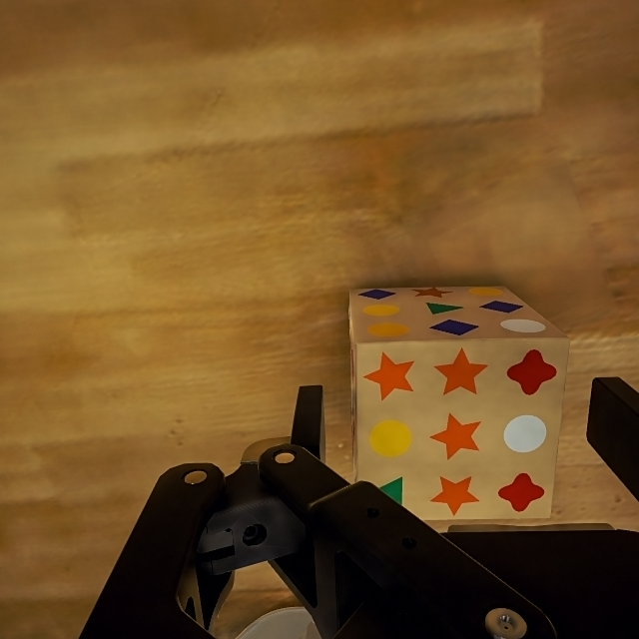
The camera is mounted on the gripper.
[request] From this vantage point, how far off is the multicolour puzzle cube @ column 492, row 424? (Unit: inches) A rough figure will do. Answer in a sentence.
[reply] The camera sees the multicolour puzzle cube @ column 492, row 424 at a depth of 6 in.
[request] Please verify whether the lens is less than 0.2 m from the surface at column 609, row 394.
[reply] yes
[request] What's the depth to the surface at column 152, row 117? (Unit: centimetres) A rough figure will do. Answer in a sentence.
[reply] The surface at column 152, row 117 is at a depth of 18 cm.
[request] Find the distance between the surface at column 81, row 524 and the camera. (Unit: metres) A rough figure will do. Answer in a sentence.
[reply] From where the picture was taken, the surface at column 81, row 524 is about 0.23 m away.
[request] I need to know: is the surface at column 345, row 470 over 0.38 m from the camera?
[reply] no
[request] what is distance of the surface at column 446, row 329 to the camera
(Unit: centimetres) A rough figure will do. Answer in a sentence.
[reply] The range from the camera to the surface at column 446, row 329 is 14 cm.
